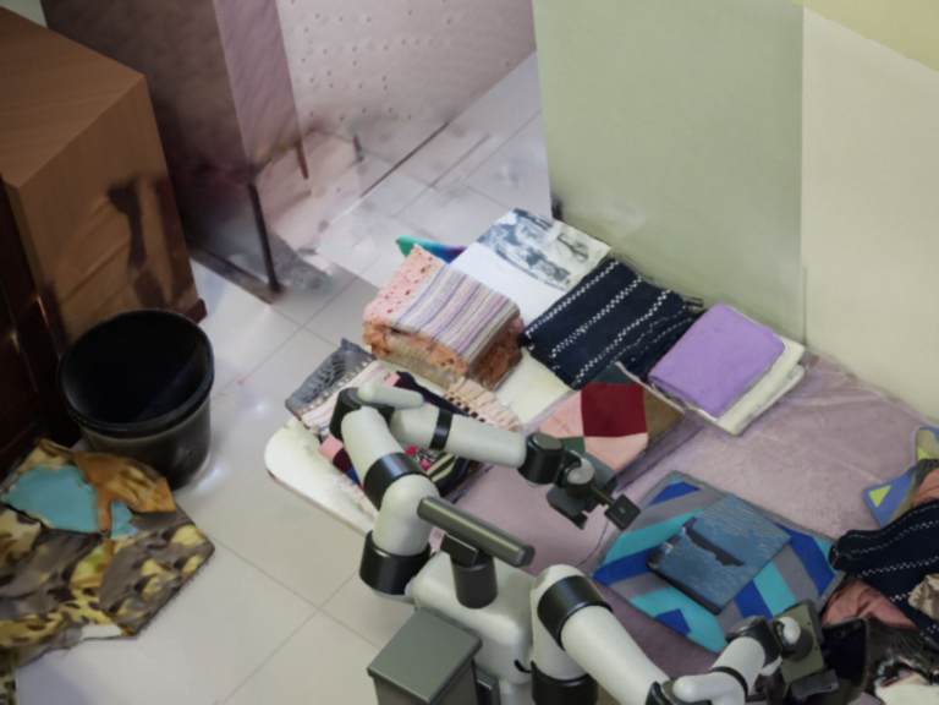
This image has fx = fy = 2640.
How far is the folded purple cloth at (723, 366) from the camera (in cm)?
475.8
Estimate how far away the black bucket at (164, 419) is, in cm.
557.5
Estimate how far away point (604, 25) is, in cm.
439.5
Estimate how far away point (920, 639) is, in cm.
406.1
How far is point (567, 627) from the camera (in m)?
3.510
